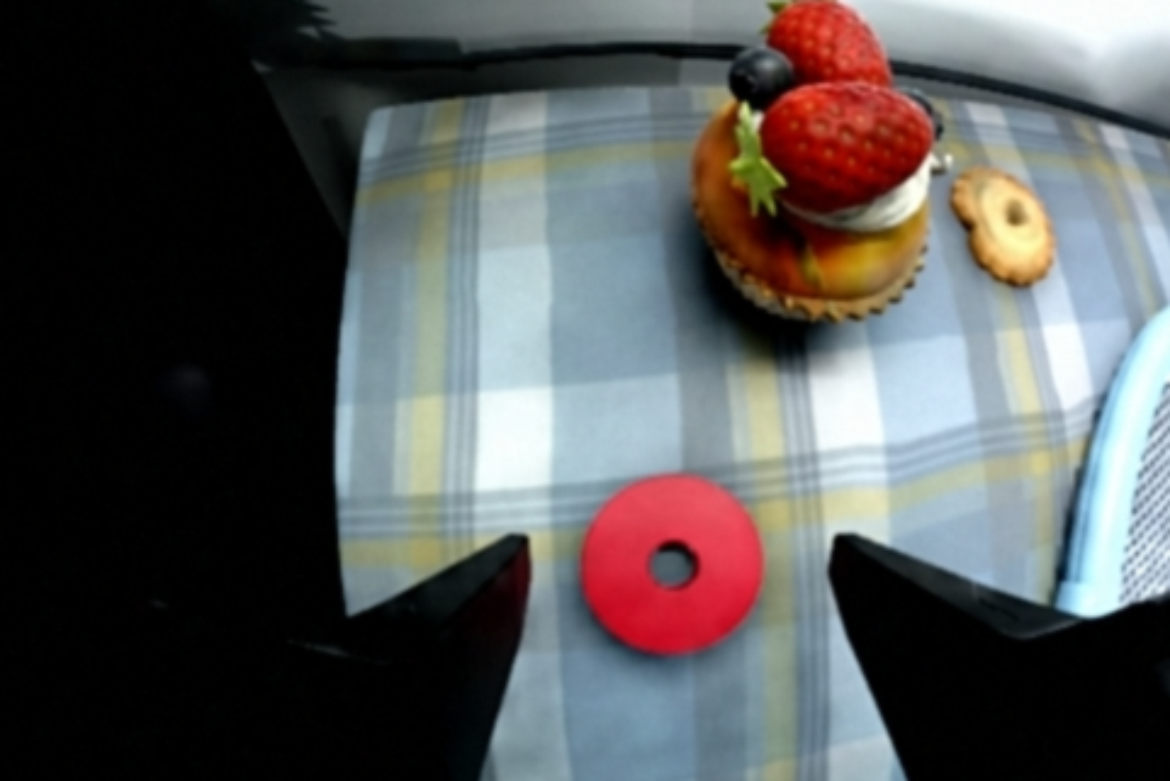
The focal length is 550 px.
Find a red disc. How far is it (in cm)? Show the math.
Position in the image: (623, 558)
Opposite edges: (581, 564), (763, 564)
Size in pixels = 763 - 581 = 182 px
Real size ≈ 4.4 cm
Distance = focal length * real size / size in pixels = 550 * 4.4 / 182 = 13.3 cm
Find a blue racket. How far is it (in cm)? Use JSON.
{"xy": [1112, 504], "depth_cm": 12.0}
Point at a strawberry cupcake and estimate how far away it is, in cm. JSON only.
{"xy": [813, 198], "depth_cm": 9.2}
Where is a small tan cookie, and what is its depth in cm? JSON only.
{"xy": [976, 195], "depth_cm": 15.5}
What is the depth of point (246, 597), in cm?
44.2
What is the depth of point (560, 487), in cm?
13.6
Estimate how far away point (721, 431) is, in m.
0.14
